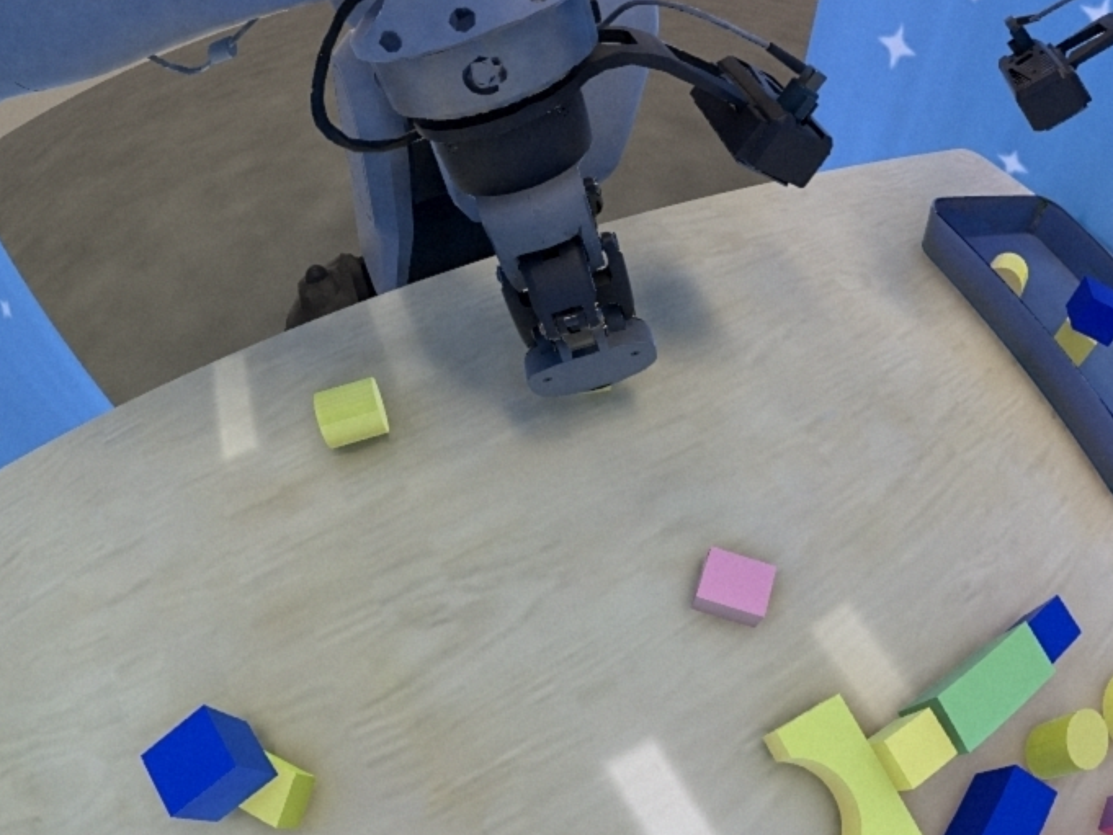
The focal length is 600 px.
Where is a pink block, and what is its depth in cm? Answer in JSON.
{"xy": [728, 590], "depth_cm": 23.4}
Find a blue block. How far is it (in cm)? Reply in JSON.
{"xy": [192, 781], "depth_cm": 13.6}
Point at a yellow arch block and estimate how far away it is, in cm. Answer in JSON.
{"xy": [860, 794], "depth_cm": 17.8}
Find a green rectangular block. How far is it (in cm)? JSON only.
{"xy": [1015, 664], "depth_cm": 19.4}
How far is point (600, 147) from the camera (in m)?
0.412
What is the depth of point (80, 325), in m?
1.323
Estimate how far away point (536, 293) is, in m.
0.213
